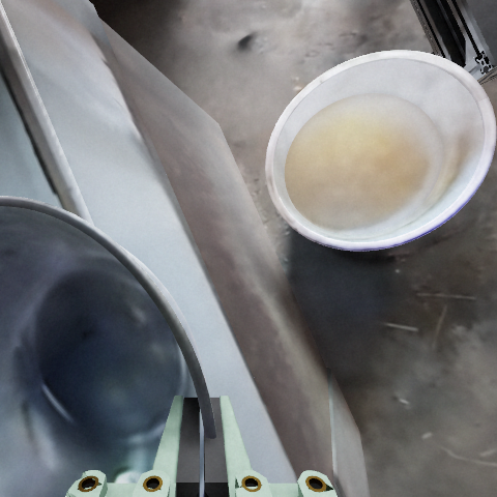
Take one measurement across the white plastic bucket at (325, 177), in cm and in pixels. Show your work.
Actual span ≈ 30.1 cm
Edge pixels: (338, 65), (423, 235)
Span in the image = √((423 − 338)² + (235 − 65)²) = 190 px
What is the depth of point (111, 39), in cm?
43.3
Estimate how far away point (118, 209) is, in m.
0.270
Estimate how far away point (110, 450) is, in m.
0.226
